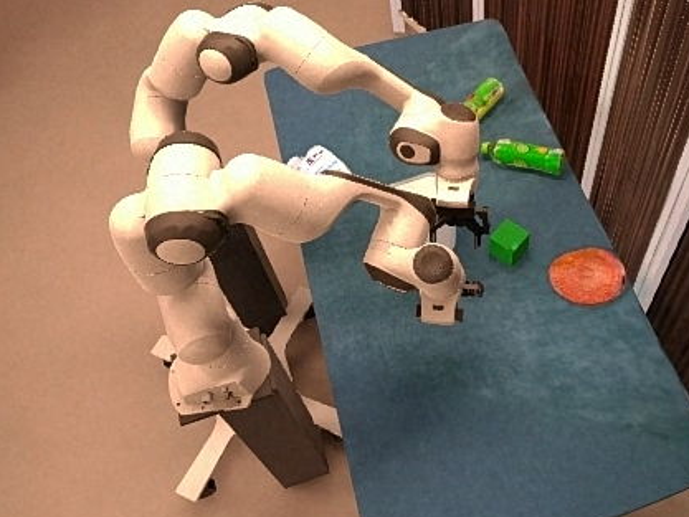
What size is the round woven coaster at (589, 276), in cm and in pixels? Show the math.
Real size ~ 17.9 cm
Opposite edges: (550, 277), (626, 277)
Apparent size = 626 - 550 = 76 px
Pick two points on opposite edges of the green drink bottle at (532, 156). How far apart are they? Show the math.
Real size ~ 20.2 cm
Opposite edges: (487, 148), (563, 162)
Apparent size = sqrt((563 - 487)**2 + (162 - 148)**2) = 77 px
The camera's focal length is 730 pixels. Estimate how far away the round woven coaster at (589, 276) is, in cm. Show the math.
Distance = focal length * real size / apparent size = 730 * 17.9 / 76 = 171.9 cm
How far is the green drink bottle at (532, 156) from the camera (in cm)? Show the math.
Distance = focal length * real size / apparent size = 730 * 20.2 / 77 = 191.5 cm
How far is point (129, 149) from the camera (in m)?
2.965
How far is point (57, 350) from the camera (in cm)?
247.1
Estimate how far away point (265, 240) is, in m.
2.694
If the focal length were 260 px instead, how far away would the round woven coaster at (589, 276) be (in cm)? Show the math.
Distance = focal length * real size / apparent size = 260 * 17.9 / 76 = 61.2 cm
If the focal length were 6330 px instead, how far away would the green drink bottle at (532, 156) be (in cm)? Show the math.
Distance = focal length * real size / apparent size = 6330 * 20.2 / 77 = 1660.6 cm
